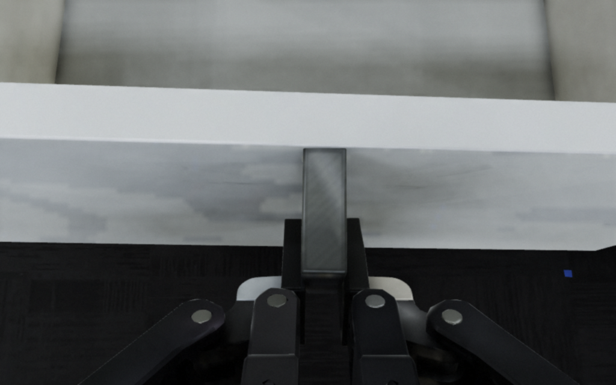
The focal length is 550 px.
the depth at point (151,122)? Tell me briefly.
About 14.3 centimeters from the camera.
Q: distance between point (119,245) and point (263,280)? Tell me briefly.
My estimate is 147.7 centimeters.
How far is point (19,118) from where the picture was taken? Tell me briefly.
That's 14.0 centimeters.
